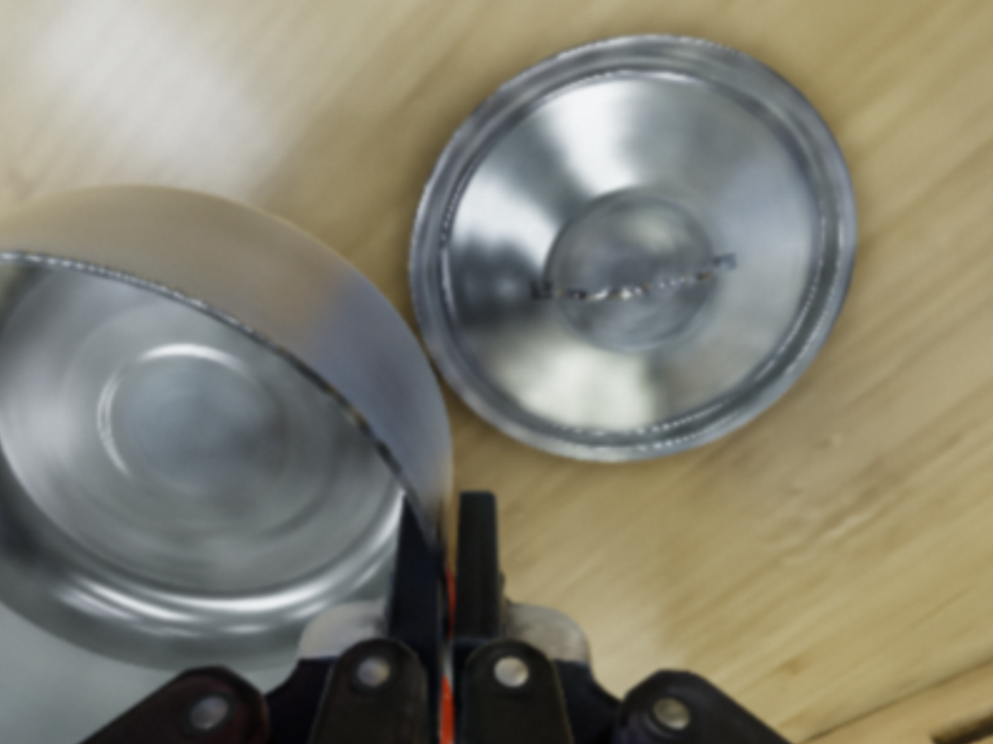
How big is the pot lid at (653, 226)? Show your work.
Physical span ≈ 12.1 cm
Edges: (471, 409), (794, 86)
Apparent span = sqrt((794 - 471)^2 + (409 - 86)^2) = 457 px
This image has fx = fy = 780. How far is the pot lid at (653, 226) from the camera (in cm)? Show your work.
Distance = focal length * physical span / apparent span = 780 * 12.1 / 457 = 20.7 cm
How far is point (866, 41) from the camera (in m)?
0.194
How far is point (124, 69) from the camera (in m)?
0.199
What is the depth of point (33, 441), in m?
0.173
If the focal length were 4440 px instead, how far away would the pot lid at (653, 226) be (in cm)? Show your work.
Distance = focal length * physical span / apparent span = 4440 * 12.1 / 457 = 117.6 cm
